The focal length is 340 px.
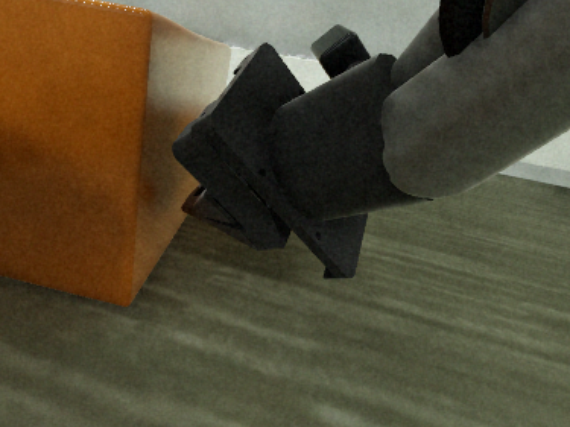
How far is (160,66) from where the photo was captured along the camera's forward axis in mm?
149

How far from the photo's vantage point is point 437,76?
0.093m

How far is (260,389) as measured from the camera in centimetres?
16.7

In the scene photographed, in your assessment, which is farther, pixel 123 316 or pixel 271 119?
pixel 123 316

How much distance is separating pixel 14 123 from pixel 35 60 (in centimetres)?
3.4

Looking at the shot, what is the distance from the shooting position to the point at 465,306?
289 millimetres

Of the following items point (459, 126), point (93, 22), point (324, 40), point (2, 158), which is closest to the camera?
point (459, 126)

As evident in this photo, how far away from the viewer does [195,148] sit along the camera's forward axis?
0.126m

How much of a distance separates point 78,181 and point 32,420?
0.101 m

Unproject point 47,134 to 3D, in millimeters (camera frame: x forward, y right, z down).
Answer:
(143, -115, -38)

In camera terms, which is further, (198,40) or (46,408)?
(198,40)

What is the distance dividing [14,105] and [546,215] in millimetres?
689

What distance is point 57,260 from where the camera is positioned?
0.171m

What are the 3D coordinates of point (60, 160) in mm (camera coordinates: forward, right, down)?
(148, -112, -27)

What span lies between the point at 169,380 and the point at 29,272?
10.4 cm

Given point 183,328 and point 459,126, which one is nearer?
point 459,126

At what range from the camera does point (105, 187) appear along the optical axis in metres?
0.155

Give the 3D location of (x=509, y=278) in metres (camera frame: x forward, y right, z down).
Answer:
(0.353, 0.191, 0.055)

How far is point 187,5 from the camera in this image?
76.9cm

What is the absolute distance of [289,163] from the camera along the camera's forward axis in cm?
13.4

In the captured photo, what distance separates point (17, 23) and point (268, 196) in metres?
0.133

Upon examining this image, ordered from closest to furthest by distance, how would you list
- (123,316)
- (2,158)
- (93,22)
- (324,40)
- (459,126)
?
1. (459,126)
2. (93,22)
3. (2,158)
4. (123,316)
5. (324,40)

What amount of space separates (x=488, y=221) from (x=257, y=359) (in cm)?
42.6
